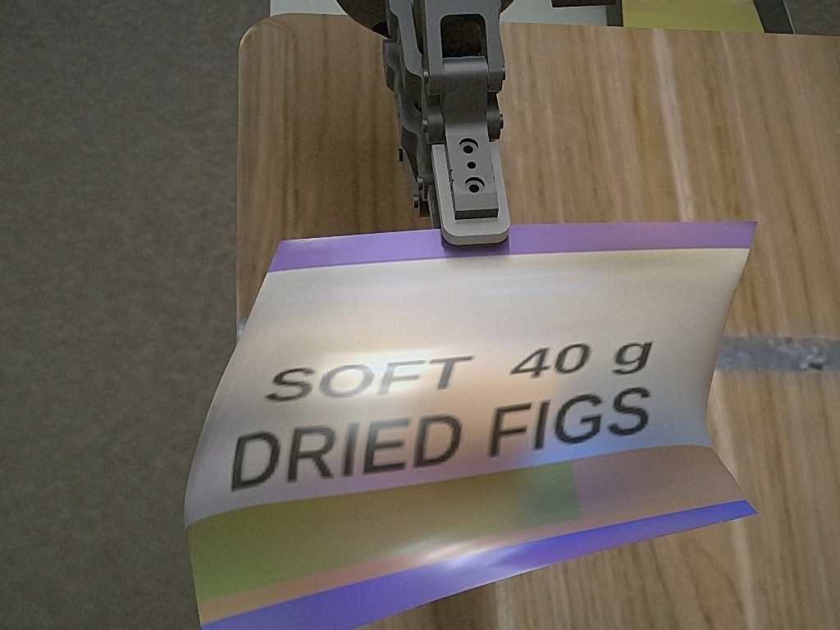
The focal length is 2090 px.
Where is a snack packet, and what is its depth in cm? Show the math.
Location: (442, 367)
Edge pixels: (200, 436), (706, 416)
Size in the image = sqrt((706 - 200)^2 + (436 - 416)^2) = 506 px
Actual size ≈ 15.4 cm
Depth = focal length * actual size / size in the image = 2090 * 15.4 / 506 = 63.6 cm
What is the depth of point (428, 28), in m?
0.683
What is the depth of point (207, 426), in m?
0.633
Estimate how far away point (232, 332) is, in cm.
206.0
